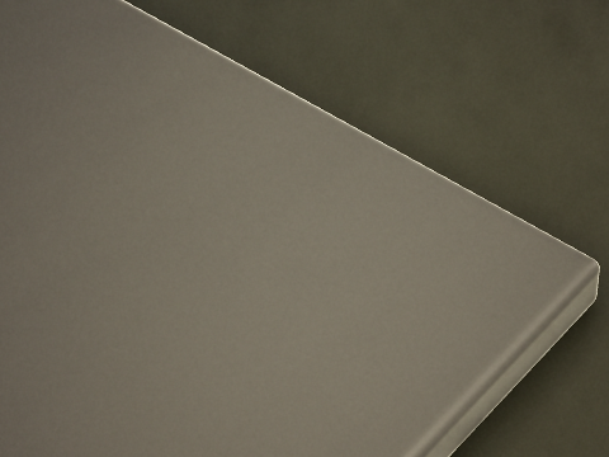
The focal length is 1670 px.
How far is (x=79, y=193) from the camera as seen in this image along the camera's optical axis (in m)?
0.620

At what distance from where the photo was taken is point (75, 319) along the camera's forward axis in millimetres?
579

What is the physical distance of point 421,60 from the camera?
2.266 feet

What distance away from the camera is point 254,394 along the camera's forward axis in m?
0.553

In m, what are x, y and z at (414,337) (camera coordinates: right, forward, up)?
(0.037, 0.565, -0.037)

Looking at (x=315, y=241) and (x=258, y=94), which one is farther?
(x=258, y=94)

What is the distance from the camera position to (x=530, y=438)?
1.840ft

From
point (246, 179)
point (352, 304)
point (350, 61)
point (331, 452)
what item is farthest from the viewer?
point (350, 61)

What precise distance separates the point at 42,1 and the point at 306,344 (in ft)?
0.714

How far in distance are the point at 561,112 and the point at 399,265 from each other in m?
0.120

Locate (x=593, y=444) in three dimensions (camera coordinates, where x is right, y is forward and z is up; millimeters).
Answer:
(97, 558, -72)

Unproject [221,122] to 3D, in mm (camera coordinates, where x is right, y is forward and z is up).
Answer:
(-32, 641, 41)

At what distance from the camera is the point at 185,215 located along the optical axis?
60.9cm

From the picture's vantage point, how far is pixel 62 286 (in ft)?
1.935

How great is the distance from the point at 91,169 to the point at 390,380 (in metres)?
0.151

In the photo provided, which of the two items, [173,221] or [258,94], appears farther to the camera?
[258,94]

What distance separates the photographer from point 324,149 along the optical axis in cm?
62.8

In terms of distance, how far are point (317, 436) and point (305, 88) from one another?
0.190 meters

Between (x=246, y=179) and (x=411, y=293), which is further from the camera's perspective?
(x=246, y=179)

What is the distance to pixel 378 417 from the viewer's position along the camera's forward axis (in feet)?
1.784

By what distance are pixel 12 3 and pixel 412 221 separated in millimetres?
210

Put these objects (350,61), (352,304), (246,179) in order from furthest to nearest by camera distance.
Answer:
(350,61) → (246,179) → (352,304)

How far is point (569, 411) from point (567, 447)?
1.5cm
